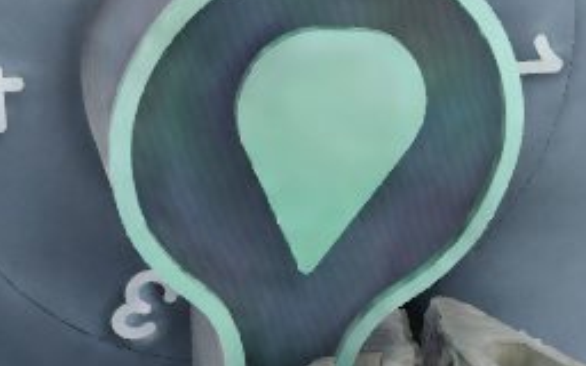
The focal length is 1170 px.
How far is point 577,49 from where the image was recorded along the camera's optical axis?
0.139m

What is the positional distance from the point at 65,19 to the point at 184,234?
1.05 inches

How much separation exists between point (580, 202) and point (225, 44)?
0.206ft

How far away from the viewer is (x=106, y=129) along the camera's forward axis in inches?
4.27

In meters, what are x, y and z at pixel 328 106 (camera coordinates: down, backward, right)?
(-0.007, -0.110, 0.003)

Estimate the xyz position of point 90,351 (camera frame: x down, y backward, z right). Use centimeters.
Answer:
(2.0, -14.0, -2.4)

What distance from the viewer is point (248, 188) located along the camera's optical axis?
0.371 feet

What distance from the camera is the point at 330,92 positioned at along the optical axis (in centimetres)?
11.0

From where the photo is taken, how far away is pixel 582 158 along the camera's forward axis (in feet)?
0.481

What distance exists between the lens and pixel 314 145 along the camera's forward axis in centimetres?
11.2

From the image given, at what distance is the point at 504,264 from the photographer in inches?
5.92

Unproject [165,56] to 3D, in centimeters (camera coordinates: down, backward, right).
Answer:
(-1.1, -10.5, -1.1)

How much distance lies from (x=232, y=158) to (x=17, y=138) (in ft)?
0.091

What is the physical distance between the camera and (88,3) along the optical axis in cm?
12.1

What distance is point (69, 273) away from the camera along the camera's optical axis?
134 millimetres
